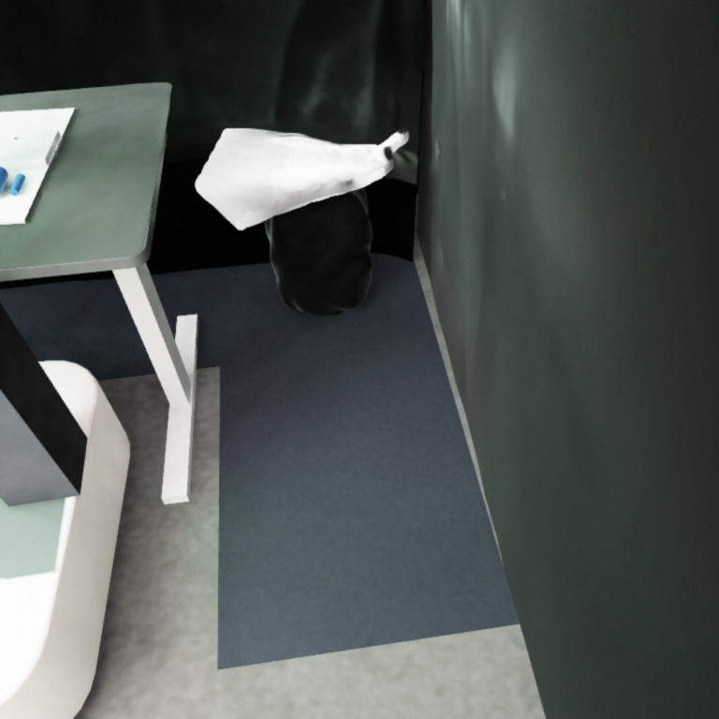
The spot at (x=30, y=638) lies at roughly 111cm from the camera.
In camera coordinates, the spot at (x=57, y=630) has a depth of 115cm.
The photo places the spot at (x=35, y=643) at a depth of 110cm.
The spot at (x=184, y=341) has a depth from the camera of 192cm.
The camera is separated from the spot at (x=344, y=183) by 153cm.
Straight-line distance, the white sheet @ (x=250, y=188) to the spot at (x=184, y=341): 64cm.
